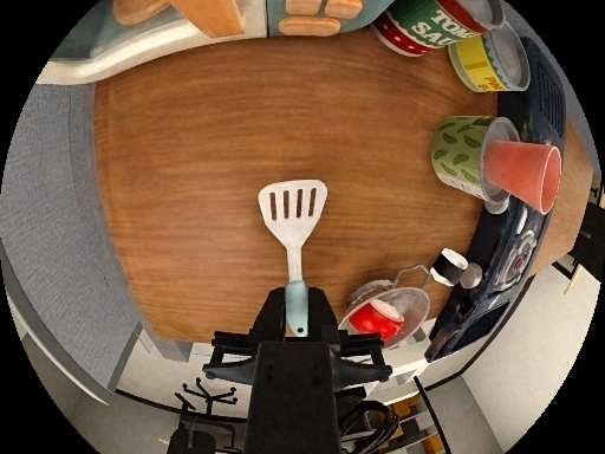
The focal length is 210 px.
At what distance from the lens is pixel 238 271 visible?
0.169 m

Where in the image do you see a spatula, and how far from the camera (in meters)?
(281, 229), 0.124 meters

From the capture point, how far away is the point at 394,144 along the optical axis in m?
0.139

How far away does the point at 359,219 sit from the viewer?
16.1 cm

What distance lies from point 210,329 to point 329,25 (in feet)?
0.926

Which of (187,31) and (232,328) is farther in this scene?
(232,328)

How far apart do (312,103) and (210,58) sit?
0.079 meters

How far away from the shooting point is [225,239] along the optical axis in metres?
0.156

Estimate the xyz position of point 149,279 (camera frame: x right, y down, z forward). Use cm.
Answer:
(-15.1, 5.2, 16.4)

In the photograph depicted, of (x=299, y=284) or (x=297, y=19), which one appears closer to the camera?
(x=297, y=19)

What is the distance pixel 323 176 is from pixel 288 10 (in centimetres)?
11.0

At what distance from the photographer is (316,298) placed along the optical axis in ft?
0.419

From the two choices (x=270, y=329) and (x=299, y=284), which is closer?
(x=270, y=329)

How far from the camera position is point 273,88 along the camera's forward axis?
4.53 inches

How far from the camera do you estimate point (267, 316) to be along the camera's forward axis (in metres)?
0.110

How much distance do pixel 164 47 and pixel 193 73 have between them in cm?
3.0

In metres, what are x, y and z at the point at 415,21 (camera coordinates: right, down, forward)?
(0.064, -0.117, 0.065)

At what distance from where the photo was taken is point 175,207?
0.140 m

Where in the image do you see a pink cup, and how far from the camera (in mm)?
[508, 164], 79 mm
